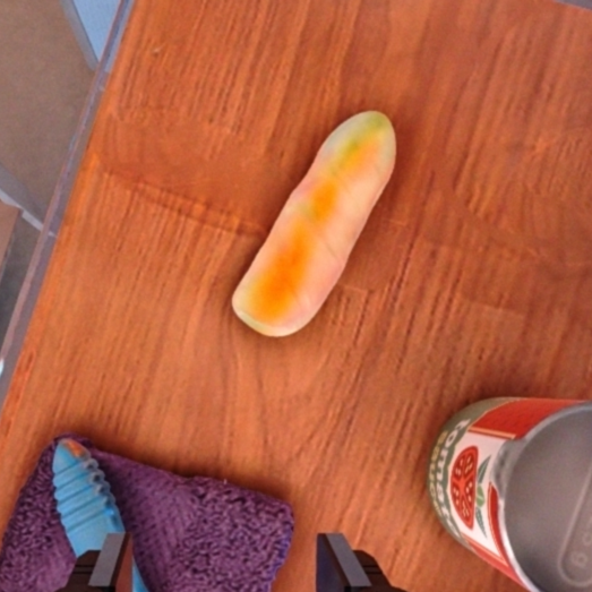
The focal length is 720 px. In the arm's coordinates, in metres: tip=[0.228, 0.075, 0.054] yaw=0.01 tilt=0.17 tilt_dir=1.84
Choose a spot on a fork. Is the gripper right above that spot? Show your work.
Fork: pixel (75, 498)
Where the gripper would land: (227, 518)
Gap right in the picture ~ -0.058 m
Gap up in the picture ~ 0.009 m
Picture right, in the arm's axes = (cos(yaw), sin(yaw)) = (cos(0.01), sin(0.01)) = (1.000, 0.010)
Picture up, in the arm's axes = (-sin(yaw), cos(yaw)) = (-0.010, 1.000)
Move = gap right * picture right + gap up * picture up = -0.058 * (1.000, 0.010) + 0.009 * (-0.010, 1.000) = (-0.058, 0.008) m
Target = tip + move = (0.228, 0.075) + (-0.058, 0.008) = (0.170, 0.083) m
Distance to move = sqrt((-0.058)**2 + 0.008**2) = 0.059 m
Lined up (within 0.02 m)? 0.059 >= 0.02, so no
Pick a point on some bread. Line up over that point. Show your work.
Bread: pixel (306, 266)
Where the gripper would land: (227, 518)
Gap right in the picture ~ 0.030 m
Gap up in the picture ~ 0.097 m
Picture right, in the arm's axes = (cos(yaw), sin(yaw)) = (cos(0.01), sin(0.01)) = (1.000, 0.010)
Picture up, in the arm's axes = (-sin(yaw), cos(yaw)) = (-0.010, 1.000)
Move = gap right * picture right + gap up * picture up = 0.030 * (1.000, 0.010) + 0.097 * (-0.010, 1.000) = (0.029, 0.097) m
Target = tip + move = (0.228, 0.075) + (0.029, 0.097) = (0.257, 0.172) m
Distance to move = sqrt(0.029**2 + 0.097**2) = 0.101 m
Lined up before the move (within 0.02 m)? 0.101 >= 0.02, so no
